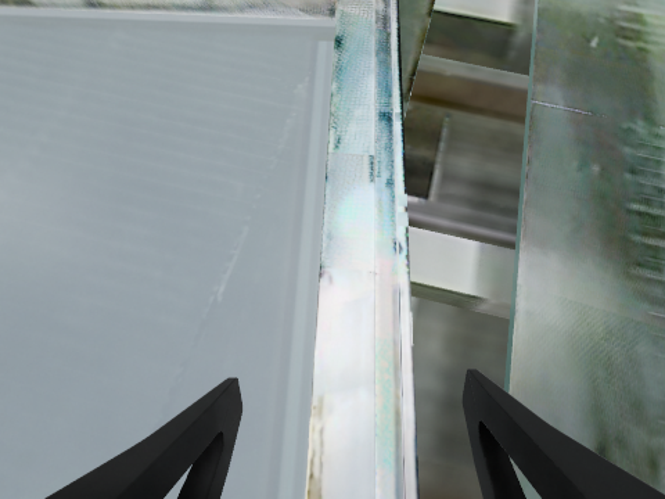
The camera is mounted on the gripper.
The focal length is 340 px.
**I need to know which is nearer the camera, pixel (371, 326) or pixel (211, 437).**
Pixel (211, 437).

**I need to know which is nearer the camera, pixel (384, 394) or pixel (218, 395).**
Pixel (218, 395).

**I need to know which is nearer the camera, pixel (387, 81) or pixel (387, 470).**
Pixel (387, 470).

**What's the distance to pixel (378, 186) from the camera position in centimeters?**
~17 cm.

